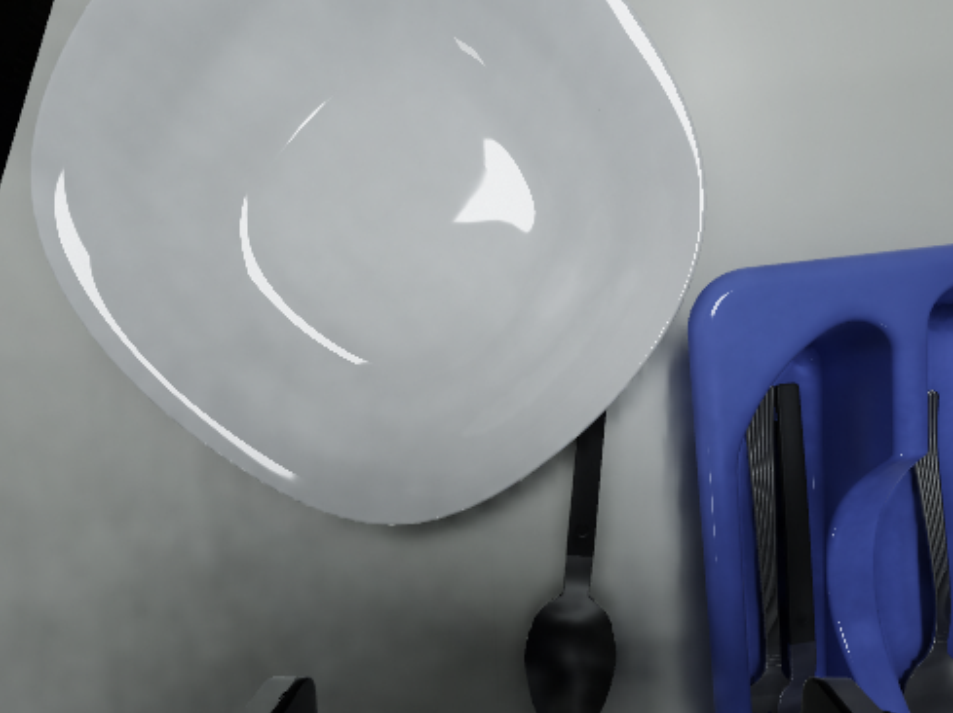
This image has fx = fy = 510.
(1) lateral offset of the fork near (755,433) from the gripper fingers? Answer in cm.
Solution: Right: 8.8 cm
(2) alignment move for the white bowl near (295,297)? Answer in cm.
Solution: Left: 10.4 cm, up: 8.5 cm
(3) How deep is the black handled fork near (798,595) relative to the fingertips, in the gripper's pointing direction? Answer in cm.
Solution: ~11.3 cm
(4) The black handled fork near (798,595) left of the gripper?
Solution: No
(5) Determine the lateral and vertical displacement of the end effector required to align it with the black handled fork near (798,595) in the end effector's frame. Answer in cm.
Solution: Right: 10.8 cm, down: 4.2 cm
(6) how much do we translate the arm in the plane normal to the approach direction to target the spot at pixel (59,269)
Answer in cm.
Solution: Left: 16.9 cm, up: 9.1 cm
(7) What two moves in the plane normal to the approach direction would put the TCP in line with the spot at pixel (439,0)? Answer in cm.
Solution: Left: 3.9 cm, up: 18.6 cm
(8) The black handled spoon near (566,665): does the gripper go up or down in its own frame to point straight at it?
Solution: Down
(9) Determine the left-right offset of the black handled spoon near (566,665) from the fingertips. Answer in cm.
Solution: Right: 0.8 cm
